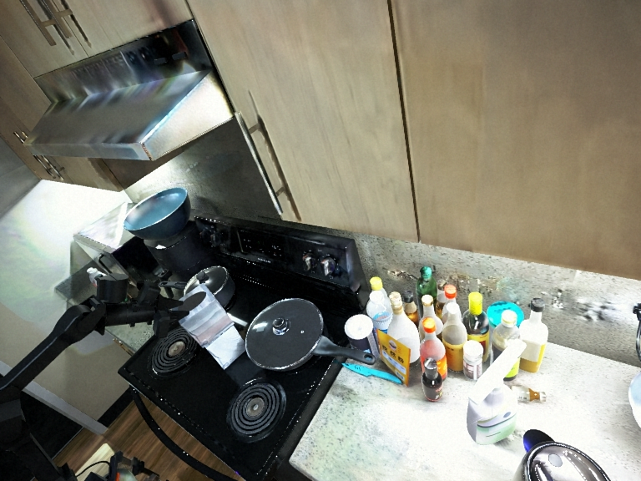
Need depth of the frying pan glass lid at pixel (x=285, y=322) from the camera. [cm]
roughly 105.2 cm

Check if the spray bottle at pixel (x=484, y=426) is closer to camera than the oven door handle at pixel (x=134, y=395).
yes

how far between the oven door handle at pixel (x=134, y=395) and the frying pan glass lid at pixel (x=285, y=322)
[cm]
roughly 67.8 cm

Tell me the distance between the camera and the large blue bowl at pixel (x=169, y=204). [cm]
roughly 153.8 cm

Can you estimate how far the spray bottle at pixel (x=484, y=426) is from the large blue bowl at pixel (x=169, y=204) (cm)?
roughly 145.0 cm

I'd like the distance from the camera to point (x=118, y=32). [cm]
roughly 61.1 cm

